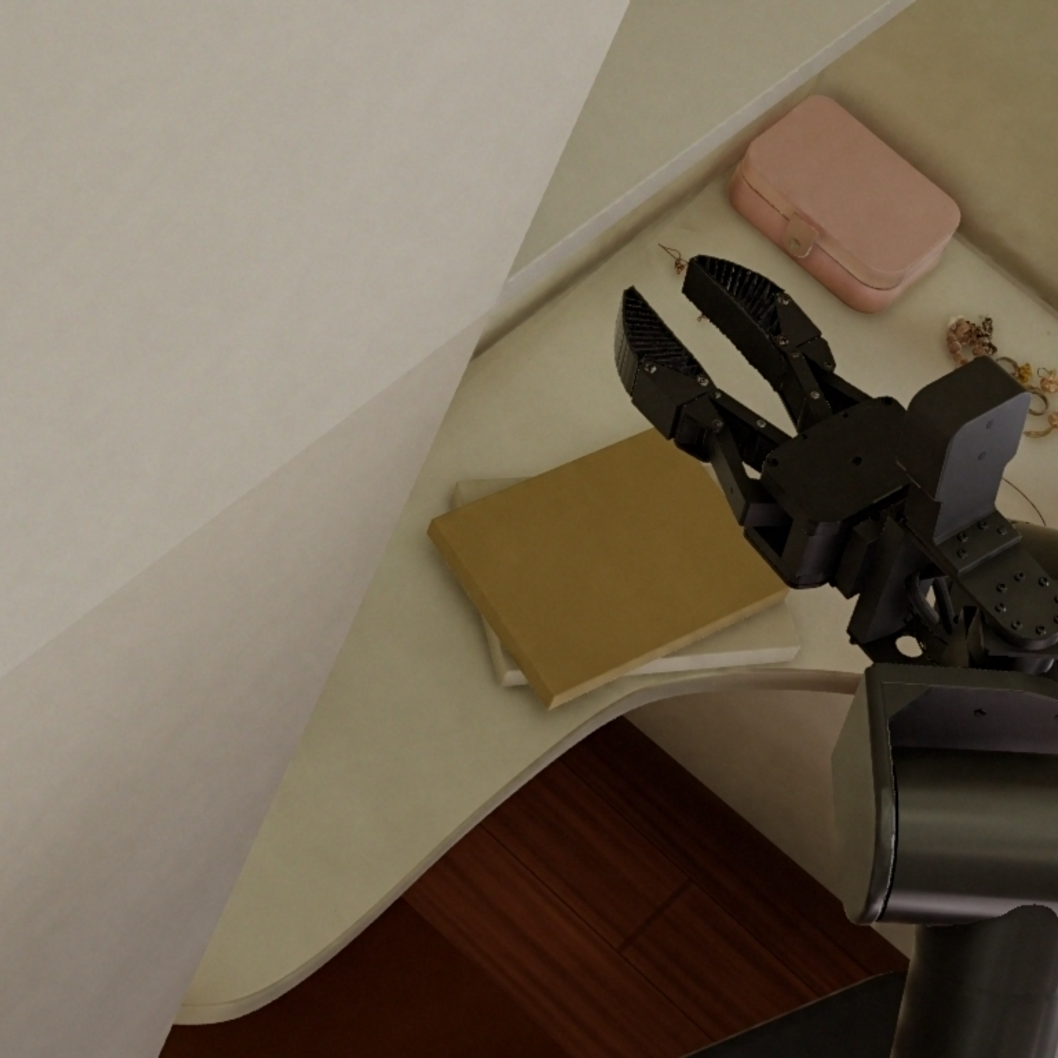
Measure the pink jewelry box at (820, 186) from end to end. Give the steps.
Actual span ≈ 16.7 cm
Opposite edges: (759, 135), (925, 274)
Span in pixels = √((925 - 759)² + (274 - 135)²) = 217 px
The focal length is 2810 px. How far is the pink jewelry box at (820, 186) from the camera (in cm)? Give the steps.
Depth = focal length × actual span / span in pixels = 2810 × 16.7 / 217 = 216.3 cm
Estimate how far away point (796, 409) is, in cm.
132.7
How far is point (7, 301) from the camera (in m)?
0.77
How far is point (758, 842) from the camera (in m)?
2.86
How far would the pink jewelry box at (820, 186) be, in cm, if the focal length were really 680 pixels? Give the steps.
Depth = focal length × actual span / span in pixels = 680 × 16.7 / 217 = 52.3 cm
